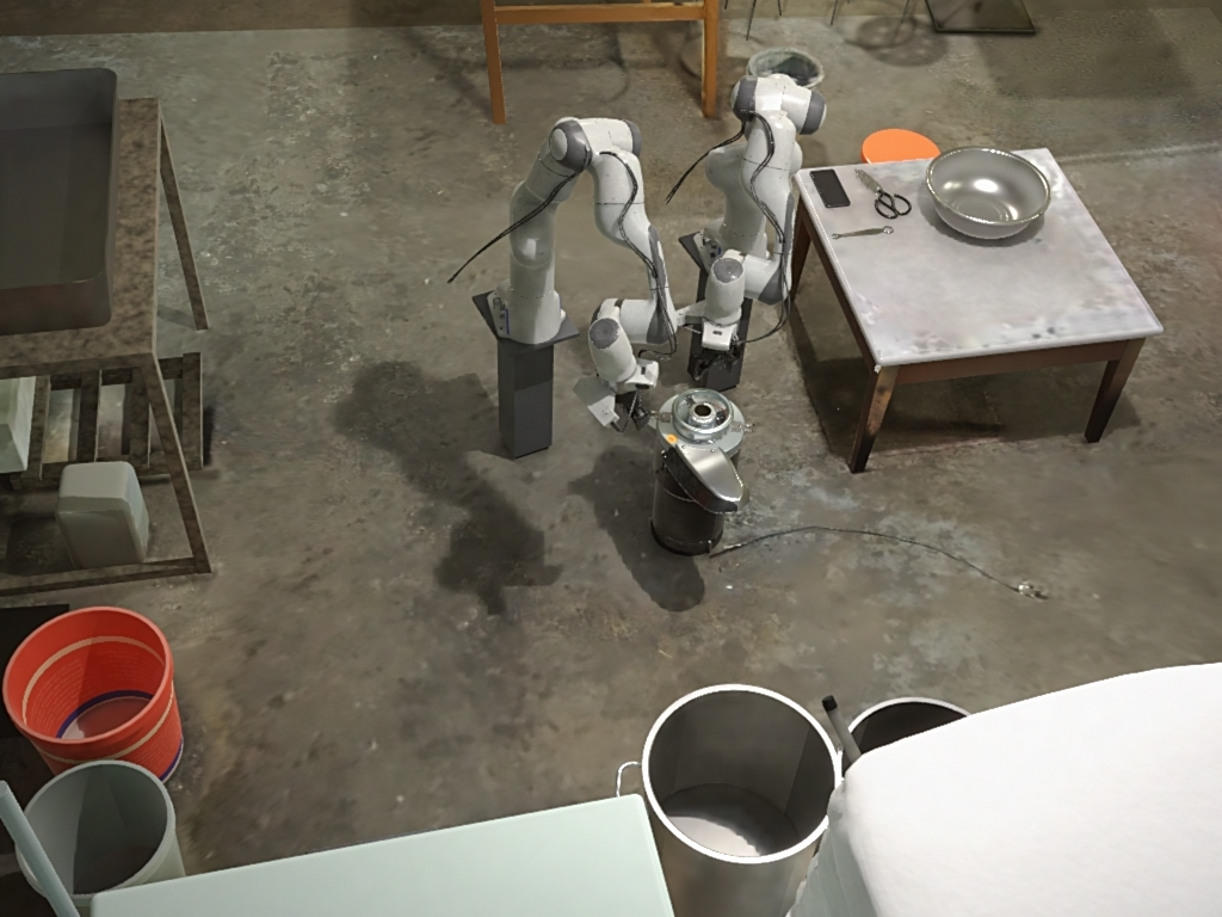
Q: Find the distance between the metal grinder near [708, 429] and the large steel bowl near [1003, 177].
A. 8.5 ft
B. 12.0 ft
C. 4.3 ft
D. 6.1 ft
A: C
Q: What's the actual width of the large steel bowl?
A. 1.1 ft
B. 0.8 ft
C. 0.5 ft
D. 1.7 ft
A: A
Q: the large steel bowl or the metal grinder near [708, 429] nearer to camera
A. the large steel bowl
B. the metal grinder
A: B
